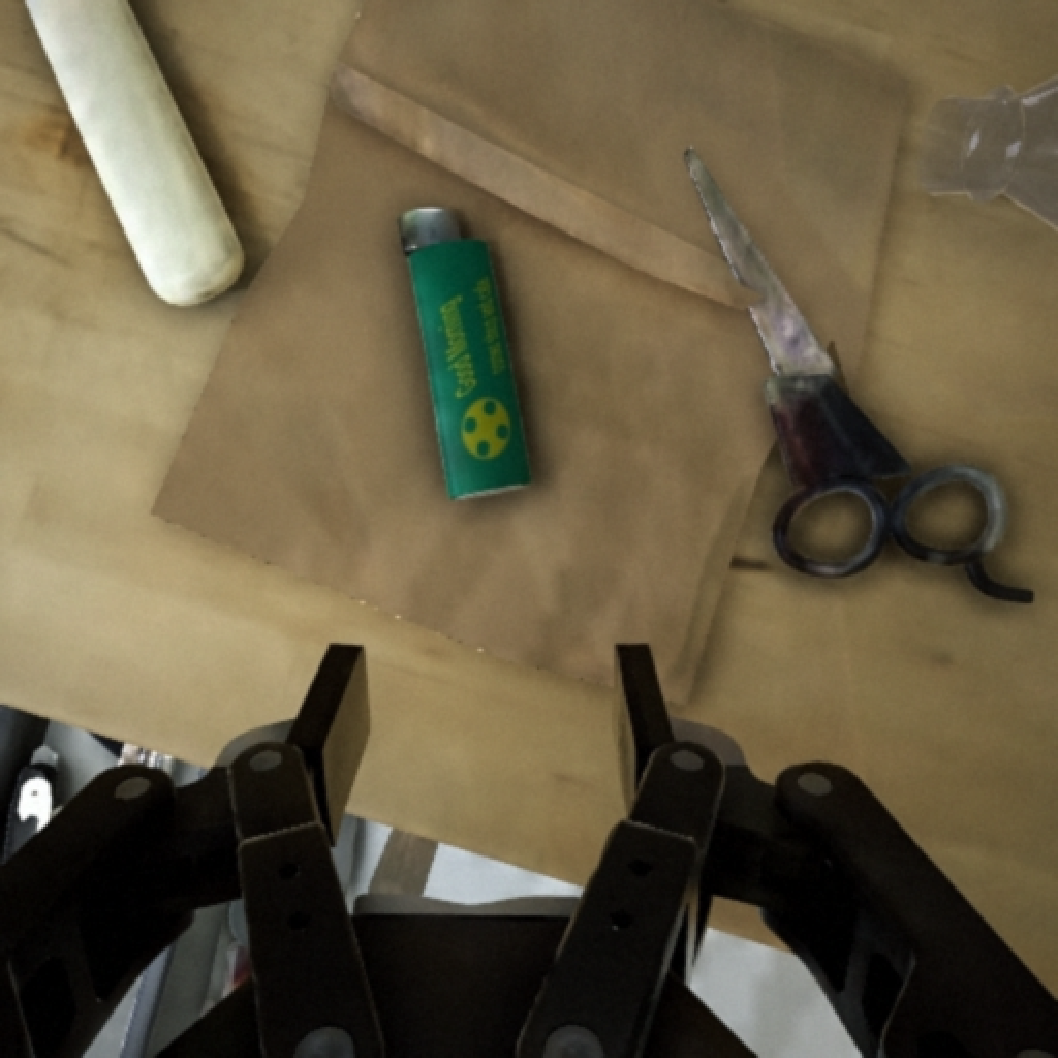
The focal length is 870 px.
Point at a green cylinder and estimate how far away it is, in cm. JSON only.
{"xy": [449, 319], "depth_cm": 25.0}
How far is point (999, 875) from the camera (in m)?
0.257
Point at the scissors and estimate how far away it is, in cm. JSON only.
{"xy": [821, 441], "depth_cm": 25.8}
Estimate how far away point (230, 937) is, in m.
0.433
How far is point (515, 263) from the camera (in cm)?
26.4
